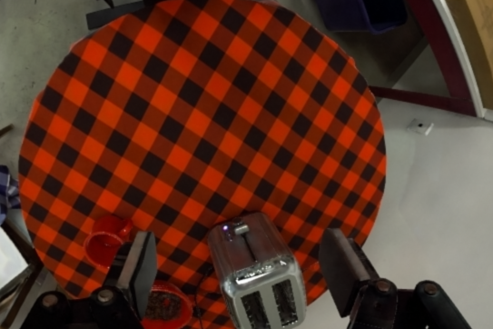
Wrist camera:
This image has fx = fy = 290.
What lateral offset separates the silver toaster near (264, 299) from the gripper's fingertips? It comes to 73 mm to the right.
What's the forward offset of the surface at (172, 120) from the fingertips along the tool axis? That'd be 431 mm.
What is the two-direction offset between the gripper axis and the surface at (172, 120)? Aligning the claw with the surface at (172, 120) in gripper coordinates takes 100 mm to the left and 50 mm down.
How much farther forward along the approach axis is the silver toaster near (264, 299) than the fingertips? Around 250 mm forward.
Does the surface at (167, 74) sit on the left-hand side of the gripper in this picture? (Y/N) Y.
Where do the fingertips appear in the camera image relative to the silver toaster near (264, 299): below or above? The fingertips appear above the silver toaster near (264, 299) in the camera image.
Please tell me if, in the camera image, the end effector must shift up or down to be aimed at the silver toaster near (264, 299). Shift down, then it points at the silver toaster near (264, 299).
